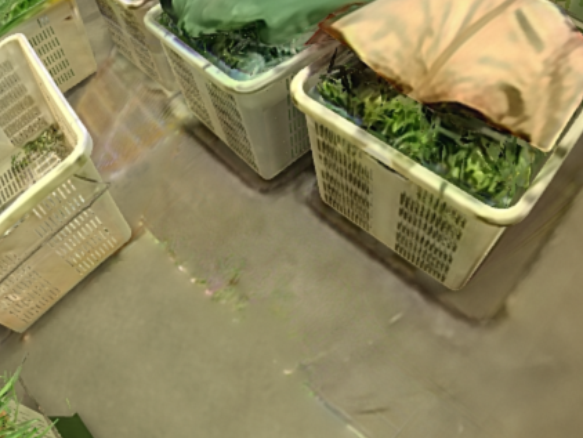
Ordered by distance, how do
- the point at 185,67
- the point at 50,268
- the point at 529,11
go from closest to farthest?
the point at 529,11, the point at 50,268, the point at 185,67

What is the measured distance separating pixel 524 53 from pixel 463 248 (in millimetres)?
365

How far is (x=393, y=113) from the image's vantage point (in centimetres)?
72.4

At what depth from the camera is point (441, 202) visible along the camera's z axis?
27.79 inches

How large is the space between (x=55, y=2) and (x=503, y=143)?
1.272m

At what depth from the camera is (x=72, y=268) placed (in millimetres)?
984

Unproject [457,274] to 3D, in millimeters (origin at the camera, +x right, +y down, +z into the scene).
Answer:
(322, 108, 843)

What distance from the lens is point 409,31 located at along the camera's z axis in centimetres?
75.7

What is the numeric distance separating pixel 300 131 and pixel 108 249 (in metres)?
0.549

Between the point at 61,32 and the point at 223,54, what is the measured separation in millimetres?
748

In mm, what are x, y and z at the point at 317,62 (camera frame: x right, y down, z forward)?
(42, -294, 829)

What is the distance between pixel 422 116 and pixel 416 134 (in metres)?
0.039

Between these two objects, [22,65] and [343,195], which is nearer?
[343,195]

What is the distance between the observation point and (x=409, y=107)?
2.383 feet

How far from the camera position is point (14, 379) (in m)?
0.533

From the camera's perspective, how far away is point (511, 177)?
2.082 feet

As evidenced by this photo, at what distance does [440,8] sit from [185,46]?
52.8cm

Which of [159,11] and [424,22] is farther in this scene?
[159,11]

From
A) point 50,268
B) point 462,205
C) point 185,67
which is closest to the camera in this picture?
point 462,205

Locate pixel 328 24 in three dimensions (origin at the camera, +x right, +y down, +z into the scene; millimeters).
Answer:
(58, -354, 781)

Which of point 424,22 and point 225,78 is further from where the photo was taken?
point 225,78

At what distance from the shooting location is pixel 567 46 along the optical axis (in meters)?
0.708

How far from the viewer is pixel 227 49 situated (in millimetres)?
875
